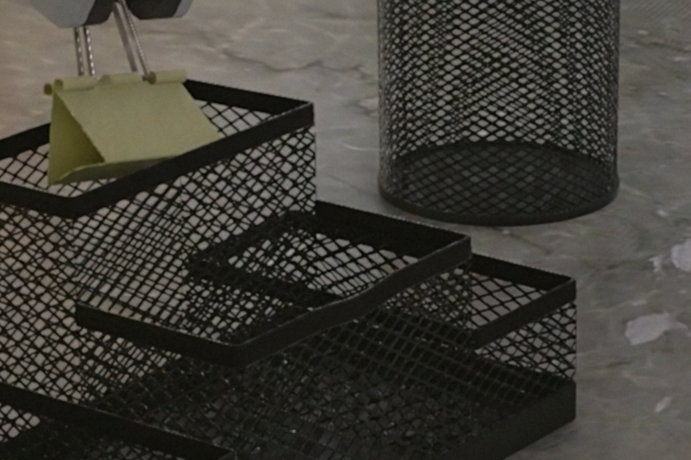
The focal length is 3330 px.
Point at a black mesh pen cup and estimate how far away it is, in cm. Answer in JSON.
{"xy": [484, 171], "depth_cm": 114.1}
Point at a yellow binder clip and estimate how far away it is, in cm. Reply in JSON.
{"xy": [131, 138], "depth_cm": 85.8}
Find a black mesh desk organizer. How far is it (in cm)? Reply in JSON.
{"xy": [383, 424], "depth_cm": 93.0}
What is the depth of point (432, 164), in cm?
115.0
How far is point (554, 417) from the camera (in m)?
0.924
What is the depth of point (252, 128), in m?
0.885
